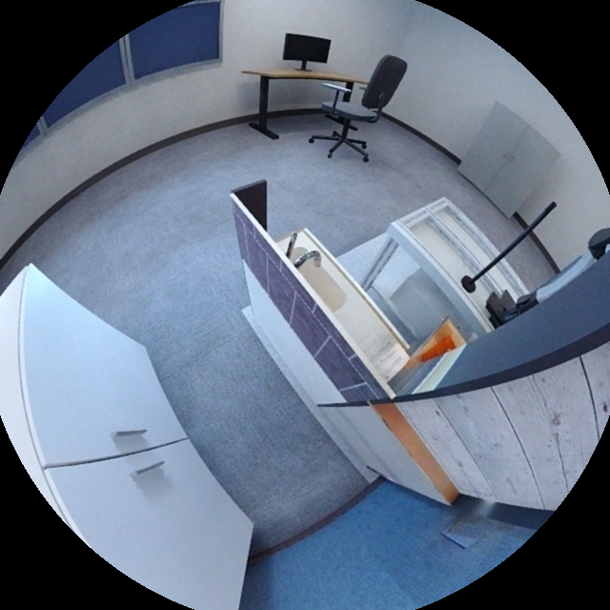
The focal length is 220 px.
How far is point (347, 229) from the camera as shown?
132.9 cm

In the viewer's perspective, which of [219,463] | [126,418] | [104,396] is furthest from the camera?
[219,463]

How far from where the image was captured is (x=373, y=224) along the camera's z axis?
1386 mm

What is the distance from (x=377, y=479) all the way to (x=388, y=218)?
1.575 meters

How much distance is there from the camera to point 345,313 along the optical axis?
434mm

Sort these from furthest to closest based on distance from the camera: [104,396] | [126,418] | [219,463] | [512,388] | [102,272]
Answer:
[102,272]
[219,463]
[126,418]
[104,396]
[512,388]

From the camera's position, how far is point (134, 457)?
0.334m

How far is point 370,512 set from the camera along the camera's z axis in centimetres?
53.9

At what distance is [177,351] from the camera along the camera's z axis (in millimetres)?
885

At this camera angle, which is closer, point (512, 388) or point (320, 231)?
point (512, 388)

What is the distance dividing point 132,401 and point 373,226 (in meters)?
1.550

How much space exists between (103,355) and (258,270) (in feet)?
1.765

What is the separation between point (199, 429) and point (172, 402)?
16.8 centimetres

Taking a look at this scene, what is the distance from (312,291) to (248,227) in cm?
21.2

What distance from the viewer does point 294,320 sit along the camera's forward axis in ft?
1.586

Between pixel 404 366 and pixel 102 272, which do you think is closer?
pixel 404 366

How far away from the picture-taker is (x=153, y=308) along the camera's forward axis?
0.952m

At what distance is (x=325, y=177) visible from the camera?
1.574m

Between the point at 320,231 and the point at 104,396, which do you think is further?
the point at 320,231

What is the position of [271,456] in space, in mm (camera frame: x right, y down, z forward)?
(-136, 608, 751)

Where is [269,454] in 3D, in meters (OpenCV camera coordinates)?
(-0.144, 0.600, 0.754)

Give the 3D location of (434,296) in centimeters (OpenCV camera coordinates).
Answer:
(49.1, -3.1, 75.3)

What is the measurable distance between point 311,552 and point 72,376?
3.001 ft
